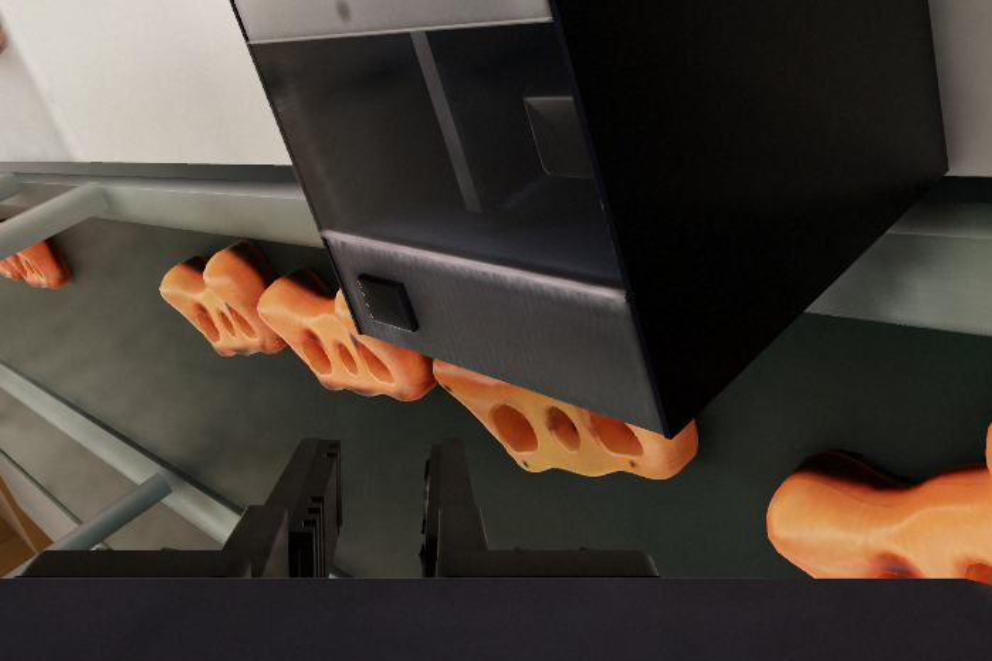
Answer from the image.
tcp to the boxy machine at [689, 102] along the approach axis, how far 0.040m.
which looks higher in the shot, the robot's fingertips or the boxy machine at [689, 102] The boxy machine at [689, 102].
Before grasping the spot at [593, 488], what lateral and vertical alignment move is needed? Right: 0.090m, then down: 0.153m.
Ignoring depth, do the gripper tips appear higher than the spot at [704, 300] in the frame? No.
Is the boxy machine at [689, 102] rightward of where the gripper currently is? Yes.
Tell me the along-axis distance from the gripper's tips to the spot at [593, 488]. 0.333m.
